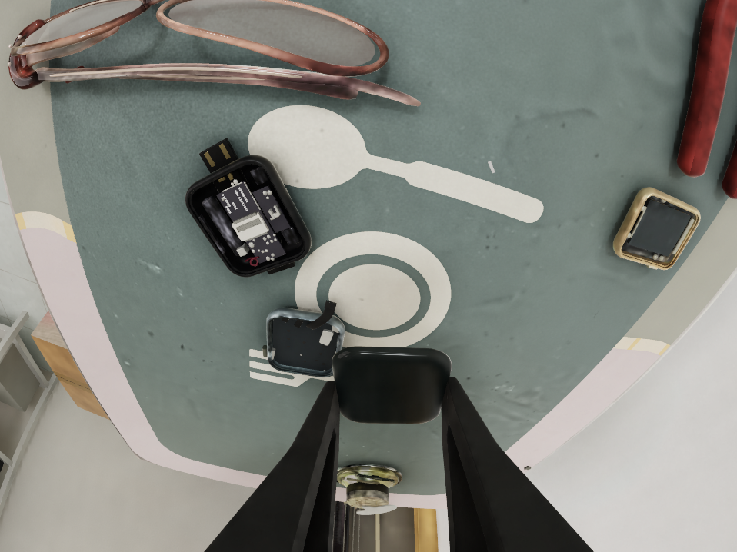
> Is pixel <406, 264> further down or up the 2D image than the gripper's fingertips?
Up
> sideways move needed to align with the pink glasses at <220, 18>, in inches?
Left: 1.8 inches
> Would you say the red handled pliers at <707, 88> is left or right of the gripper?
Right
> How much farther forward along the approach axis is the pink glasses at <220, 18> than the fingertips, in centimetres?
Approx. 3.9 centimetres
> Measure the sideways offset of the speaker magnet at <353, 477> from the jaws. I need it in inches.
Left: 1.1 inches
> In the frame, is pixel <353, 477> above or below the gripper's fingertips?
Below
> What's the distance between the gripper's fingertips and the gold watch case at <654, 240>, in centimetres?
Approx. 13.4 centimetres
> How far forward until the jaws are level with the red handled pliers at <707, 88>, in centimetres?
Approx. 4.6 centimetres
